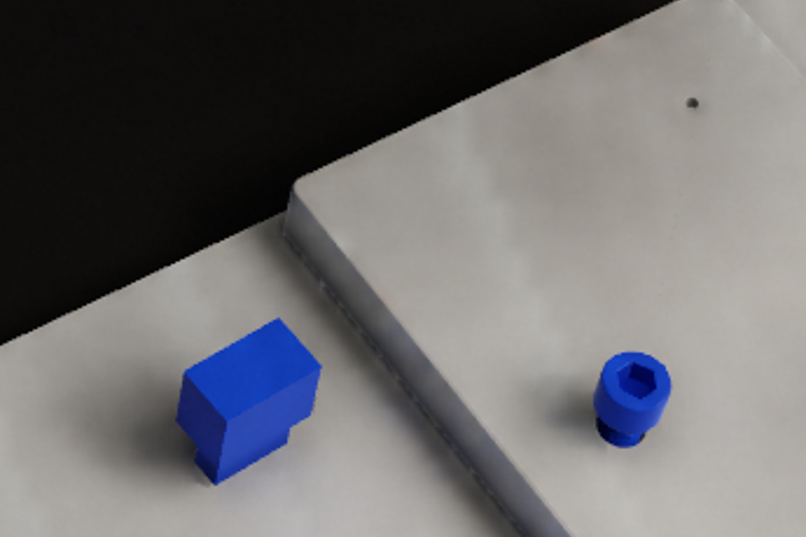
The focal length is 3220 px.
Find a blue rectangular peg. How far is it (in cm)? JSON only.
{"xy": [272, 388], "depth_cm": 55.9}
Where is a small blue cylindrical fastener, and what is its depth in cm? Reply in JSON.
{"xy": [622, 416], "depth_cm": 56.9}
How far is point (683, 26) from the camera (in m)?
0.638
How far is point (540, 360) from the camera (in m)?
0.587
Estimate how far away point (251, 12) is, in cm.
64.8
